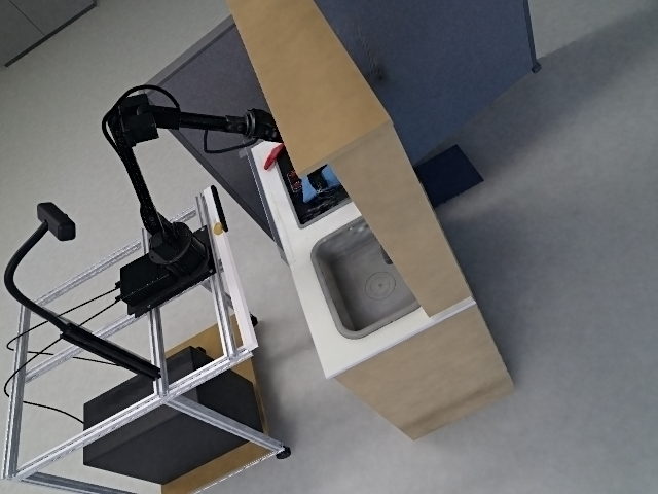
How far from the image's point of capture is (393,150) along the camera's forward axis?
1.903ft

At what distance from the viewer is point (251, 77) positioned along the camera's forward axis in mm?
1297

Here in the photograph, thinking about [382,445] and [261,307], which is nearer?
[382,445]

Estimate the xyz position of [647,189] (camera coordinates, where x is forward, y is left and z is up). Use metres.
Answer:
(1.392, -0.848, 0.152)

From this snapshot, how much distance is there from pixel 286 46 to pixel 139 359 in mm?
629

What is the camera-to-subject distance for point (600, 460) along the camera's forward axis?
112.4cm

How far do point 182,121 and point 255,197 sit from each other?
0.65 m

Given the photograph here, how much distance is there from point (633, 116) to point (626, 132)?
0.195ft

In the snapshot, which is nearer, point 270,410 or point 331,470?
point 331,470

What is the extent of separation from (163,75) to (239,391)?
2.649 feet

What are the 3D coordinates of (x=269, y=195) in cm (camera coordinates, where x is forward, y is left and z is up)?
(120.2, 13.6, 11.9)

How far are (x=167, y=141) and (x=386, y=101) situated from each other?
4.426ft

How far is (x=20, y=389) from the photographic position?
1186 mm

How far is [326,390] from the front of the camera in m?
1.48

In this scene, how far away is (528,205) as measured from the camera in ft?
4.97

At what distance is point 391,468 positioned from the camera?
4.253 ft

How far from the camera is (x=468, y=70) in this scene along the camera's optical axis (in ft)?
5.35

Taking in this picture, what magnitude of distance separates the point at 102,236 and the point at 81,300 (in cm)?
31.8

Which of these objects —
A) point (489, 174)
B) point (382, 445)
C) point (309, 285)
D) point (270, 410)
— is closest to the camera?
point (309, 285)

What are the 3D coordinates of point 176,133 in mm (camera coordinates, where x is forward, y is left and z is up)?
(1288, 376, 280)

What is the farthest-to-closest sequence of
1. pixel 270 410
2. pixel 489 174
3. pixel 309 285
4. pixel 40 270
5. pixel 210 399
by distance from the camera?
pixel 40 270
pixel 489 174
pixel 270 410
pixel 210 399
pixel 309 285

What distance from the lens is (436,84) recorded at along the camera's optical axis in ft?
5.26

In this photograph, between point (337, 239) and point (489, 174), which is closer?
point (337, 239)
